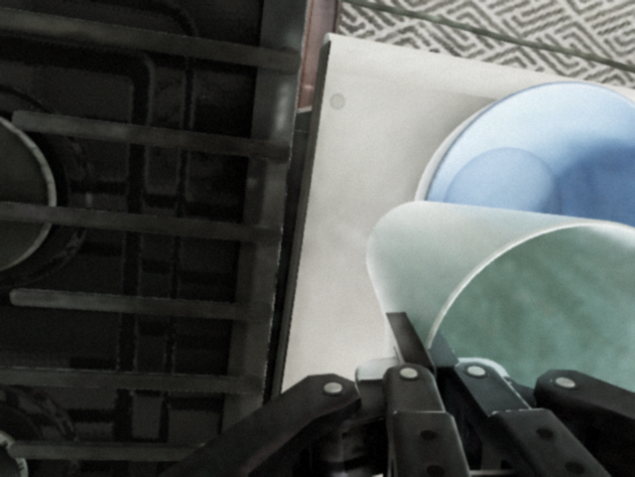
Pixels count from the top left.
> How far is the stove grate at (288, 33) from where the picture was taken? Tell me briefly.
Approximately 0.291 meters.
> the spot at (51, 31) or the spot at (219, 379) nearer to camera
Tell me briefly.
The spot at (51, 31), by the look of it.
> i need the depth for the spot at (142, 318)
Tell me briefly.
Depth: 0.357 meters.
> Depth reading at the spot at (279, 93)? Tell me briefly.
Estimated at 0.298 meters.
> Can you see whether the spot at (587, 283) or the spot at (600, 194) is farther from the camera? Answer in a sentence.
The spot at (600, 194) is further.
> Estimate the camera's range to the spot at (168, 257). Tell me briefly.
Somewhere near 0.350 meters.
